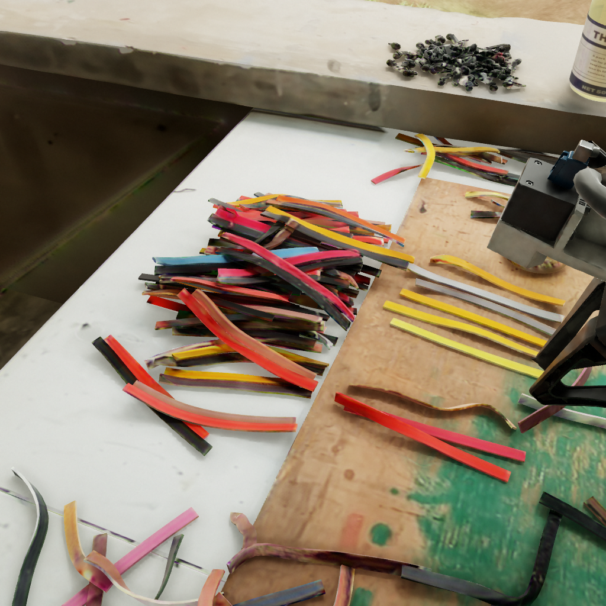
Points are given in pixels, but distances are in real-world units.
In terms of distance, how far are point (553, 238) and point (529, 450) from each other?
8.28 inches

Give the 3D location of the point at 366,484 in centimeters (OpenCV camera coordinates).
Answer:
(4.5, 12.8, 46.3)

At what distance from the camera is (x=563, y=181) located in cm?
32.3

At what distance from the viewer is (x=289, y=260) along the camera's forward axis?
0.585 metres

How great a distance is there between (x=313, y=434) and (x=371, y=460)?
0.155ft

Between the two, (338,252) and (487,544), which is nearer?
(487,544)

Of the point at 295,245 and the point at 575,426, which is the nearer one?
the point at 575,426

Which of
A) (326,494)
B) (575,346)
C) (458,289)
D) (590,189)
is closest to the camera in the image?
(590,189)

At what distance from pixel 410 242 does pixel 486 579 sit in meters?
0.338

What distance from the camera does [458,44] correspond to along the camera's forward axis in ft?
2.733

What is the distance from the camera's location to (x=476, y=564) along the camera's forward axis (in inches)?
16.60

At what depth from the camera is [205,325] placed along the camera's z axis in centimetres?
56.8

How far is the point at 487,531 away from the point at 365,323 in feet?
0.672

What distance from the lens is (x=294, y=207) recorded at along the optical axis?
649 millimetres

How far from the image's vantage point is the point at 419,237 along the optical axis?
0.664 meters

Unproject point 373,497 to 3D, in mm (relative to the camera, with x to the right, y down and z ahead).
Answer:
(49, 135, 455)

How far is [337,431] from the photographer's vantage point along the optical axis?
0.495 m
